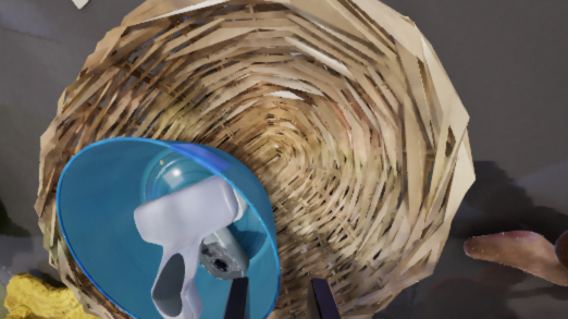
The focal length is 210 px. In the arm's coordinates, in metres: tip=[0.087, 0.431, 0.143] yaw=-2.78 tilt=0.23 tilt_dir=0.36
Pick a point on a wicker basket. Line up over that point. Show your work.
Wicker basket: pixel (301, 23)
Spot straight below the gripper: (294, 223)
Offset right in the picture ≈ 0.002 m
Offset up in the picture ≈ 0.100 m
Picture right, in the arm's axes = (cos(yaw), sin(yaw)) = (cos(-2.78), sin(-2.78)) = (-0.935, -0.354)
Picture up, in the arm's axes = (-sin(yaw), cos(yaw)) = (0.354, -0.935)
Move = offset right × picture right + offset up × picture up = 0.002 × (-0.935, -0.354) + 0.100 × (0.354, -0.935) = (0.034, -0.094) m
Goal = tip + move = (0.087, 0.431) + (0.034, -0.094) = (0.121, 0.337) m
Distance to move = √(0.034² + (-0.094)²) = 0.100 m
Already lined up (within 0.02 m)? 0.100 ≥ 0.02, so no
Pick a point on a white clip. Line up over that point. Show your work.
White clip: pixel (198, 228)
Spot straight below the gripper: (294, 223)
Offset right in the picture ≈ -0.048 m
Offset up in the picture ≈ 0.013 m, after correcting for the viewing angle (in raw pixels, the point is below the landing spot)
Picture right, in the arm's axes = (cos(yaw), sin(yaw)) = (cos(-2.78), sin(-2.78)) = (-0.935, -0.354)
Picture up, in the arm's axes = (-sin(yaw), cos(yaw)) = (0.354, -0.935)
Move = offset right × picture right + offset up × picture up = -0.048 × (-0.935, -0.354) + 0.013 × (0.354, -0.935) = (0.049, 0.005) m
Goal = tip + move = (0.087, 0.431) + (0.049, 0.005) = (0.136, 0.436) m
Distance to move = √(0.049² + 0.005²) = 0.049 m
Already lined up (within 0.02 m)? 0.049 ≥ 0.02, so no
